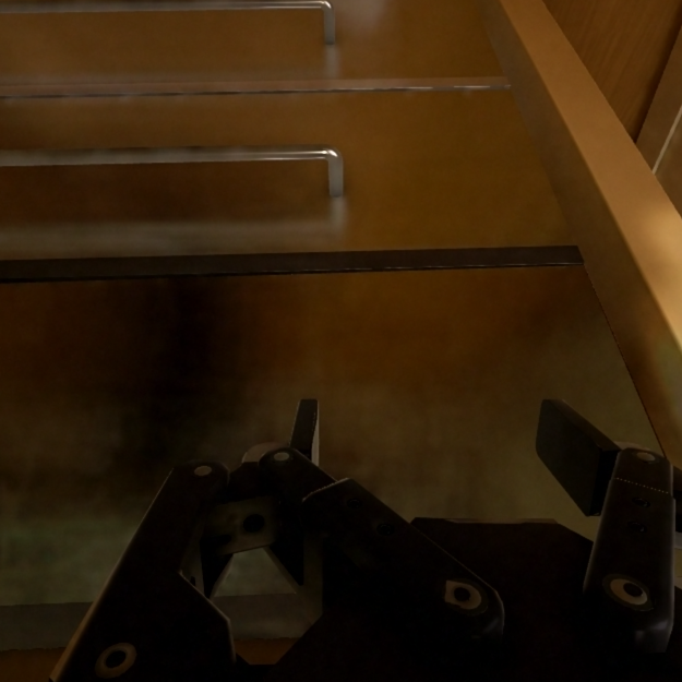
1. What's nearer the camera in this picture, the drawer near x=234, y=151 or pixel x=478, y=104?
drawer near x=234, y=151
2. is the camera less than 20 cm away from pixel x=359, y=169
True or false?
False.
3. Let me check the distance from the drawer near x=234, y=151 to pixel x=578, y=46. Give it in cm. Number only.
81.6
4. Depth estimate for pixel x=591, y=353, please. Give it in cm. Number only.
25.8
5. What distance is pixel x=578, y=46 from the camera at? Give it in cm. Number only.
80.5
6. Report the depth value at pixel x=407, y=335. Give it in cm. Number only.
26.5
